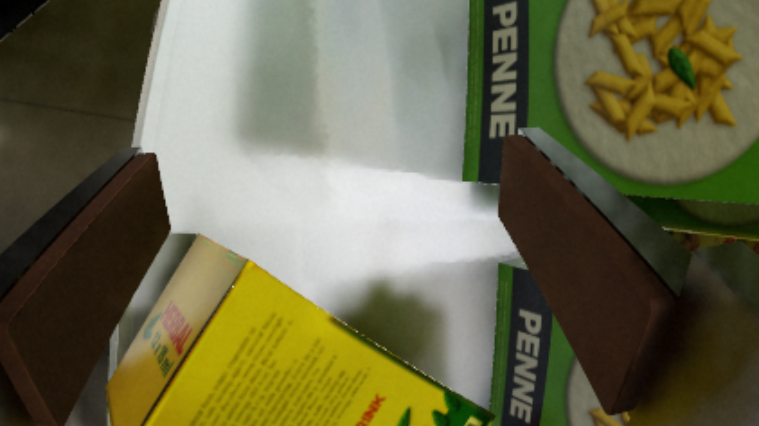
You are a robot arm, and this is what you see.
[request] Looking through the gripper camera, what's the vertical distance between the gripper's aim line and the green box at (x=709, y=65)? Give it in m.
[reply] Up by 0.017 metres
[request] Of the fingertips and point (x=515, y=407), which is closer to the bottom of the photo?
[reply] Point (x=515, y=407)
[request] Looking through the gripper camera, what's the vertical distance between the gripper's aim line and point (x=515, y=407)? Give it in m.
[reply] Down by 0.153 metres
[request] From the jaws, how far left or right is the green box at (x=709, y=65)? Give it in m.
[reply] Right by 0.109 metres
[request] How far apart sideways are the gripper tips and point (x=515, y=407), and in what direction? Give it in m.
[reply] Right by 0.086 metres
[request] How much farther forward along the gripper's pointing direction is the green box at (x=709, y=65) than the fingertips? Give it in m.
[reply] Approximately 0.044 metres
